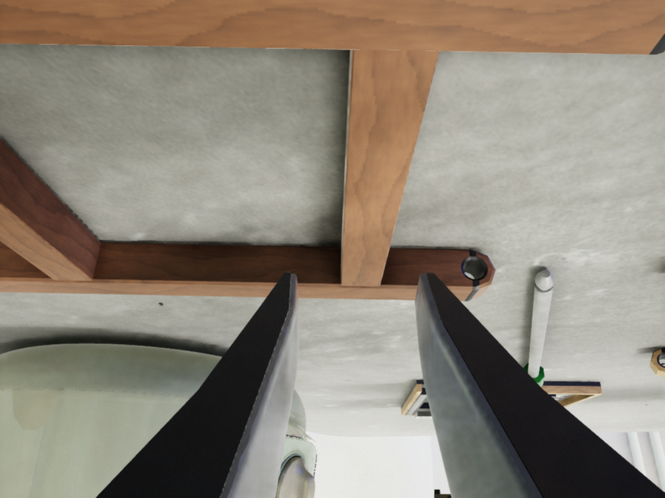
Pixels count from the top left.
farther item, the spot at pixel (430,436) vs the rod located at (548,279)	The spot at pixel (430,436).
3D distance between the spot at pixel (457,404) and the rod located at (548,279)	129 millimeters.
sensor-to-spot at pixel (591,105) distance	113 millimeters.
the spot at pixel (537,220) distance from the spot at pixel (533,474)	116 millimeters.
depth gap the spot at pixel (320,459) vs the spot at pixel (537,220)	765 millimeters.
